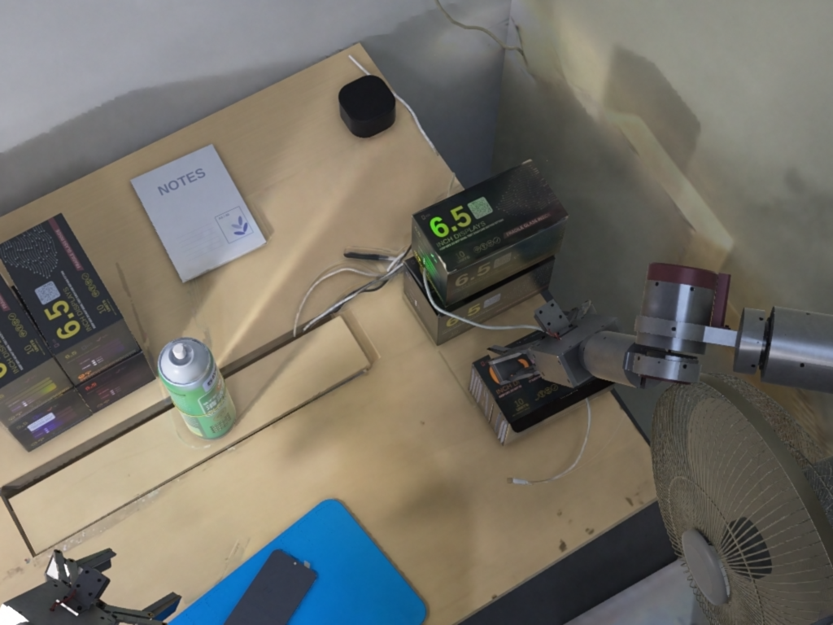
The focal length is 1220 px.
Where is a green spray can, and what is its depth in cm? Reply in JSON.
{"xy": [209, 391], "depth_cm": 145.6}
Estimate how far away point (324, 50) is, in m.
1.859
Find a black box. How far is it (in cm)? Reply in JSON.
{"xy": [80, 338], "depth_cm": 145.3}
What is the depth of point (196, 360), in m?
1.410
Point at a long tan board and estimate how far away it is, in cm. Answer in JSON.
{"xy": [317, 363], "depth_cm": 164.3}
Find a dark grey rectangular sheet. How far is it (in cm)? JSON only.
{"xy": [285, 591], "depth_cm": 151.7}
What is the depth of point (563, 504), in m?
1.575
